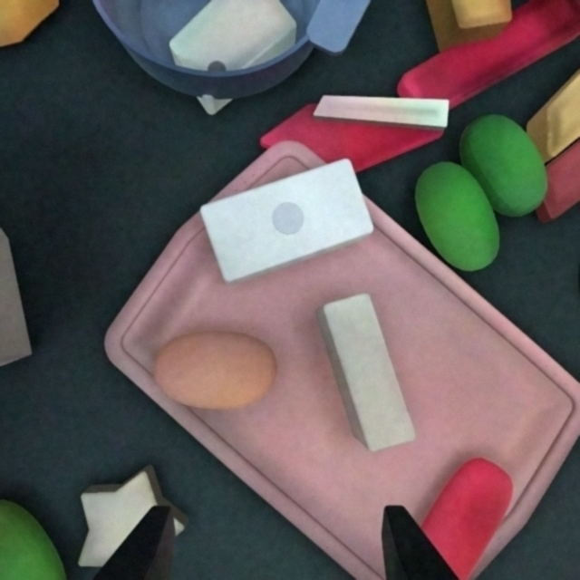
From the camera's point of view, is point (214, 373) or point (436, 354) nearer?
point (214, 373)

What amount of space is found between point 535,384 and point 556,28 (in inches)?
7.68

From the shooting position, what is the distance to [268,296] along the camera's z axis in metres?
0.28

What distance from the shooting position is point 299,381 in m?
0.28

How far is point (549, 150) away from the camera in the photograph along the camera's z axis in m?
0.28

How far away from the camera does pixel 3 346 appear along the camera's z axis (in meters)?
0.22

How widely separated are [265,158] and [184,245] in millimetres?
62

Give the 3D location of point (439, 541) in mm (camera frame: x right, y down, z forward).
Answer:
(71, 119, 257)

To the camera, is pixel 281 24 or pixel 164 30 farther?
pixel 164 30

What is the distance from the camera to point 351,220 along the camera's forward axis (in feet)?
0.87

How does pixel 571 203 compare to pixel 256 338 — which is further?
pixel 571 203

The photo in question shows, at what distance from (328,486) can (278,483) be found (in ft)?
0.08

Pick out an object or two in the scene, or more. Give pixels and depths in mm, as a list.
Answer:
- peach egg (180,372): 248 mm
- white block (291,226): 263 mm
- green ellipsoid (455,216): 271 mm

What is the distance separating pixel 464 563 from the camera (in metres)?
0.26

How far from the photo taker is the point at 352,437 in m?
0.28

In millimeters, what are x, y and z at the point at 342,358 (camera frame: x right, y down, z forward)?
(24, 31, 249)

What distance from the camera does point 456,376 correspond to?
0.28 meters

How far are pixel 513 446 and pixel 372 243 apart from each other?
129 millimetres
